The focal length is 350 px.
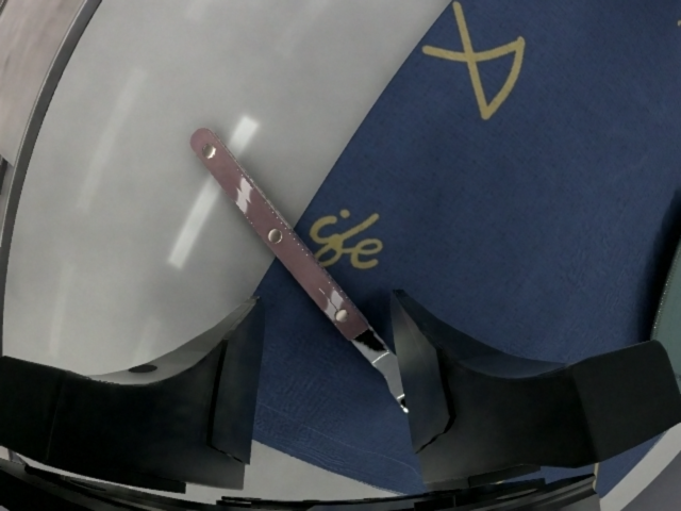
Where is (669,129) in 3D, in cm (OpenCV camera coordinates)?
(20.7, -7.9, 13.6)

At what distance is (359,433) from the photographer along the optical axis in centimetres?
18.7

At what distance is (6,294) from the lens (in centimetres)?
16.2

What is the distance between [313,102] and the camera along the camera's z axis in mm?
138

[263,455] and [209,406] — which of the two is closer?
[209,406]

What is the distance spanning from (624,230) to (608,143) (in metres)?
0.053

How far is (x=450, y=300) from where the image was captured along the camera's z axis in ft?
0.535

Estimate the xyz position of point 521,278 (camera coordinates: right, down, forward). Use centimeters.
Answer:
(9.3, 1.2, 16.1)

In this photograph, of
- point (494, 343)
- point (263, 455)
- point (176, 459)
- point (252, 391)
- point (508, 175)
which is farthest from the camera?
point (263, 455)

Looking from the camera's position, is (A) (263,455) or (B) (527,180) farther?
(A) (263,455)

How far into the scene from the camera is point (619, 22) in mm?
119

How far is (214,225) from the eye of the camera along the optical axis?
0.500 ft

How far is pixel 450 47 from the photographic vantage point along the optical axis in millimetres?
127

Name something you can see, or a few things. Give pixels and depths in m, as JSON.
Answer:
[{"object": "fork", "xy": [295, 253], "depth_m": 0.145}]

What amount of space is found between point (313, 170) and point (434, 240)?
6.3 centimetres

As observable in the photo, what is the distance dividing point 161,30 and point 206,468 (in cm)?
17.9

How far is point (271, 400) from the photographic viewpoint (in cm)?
17.9

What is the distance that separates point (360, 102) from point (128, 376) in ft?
0.430
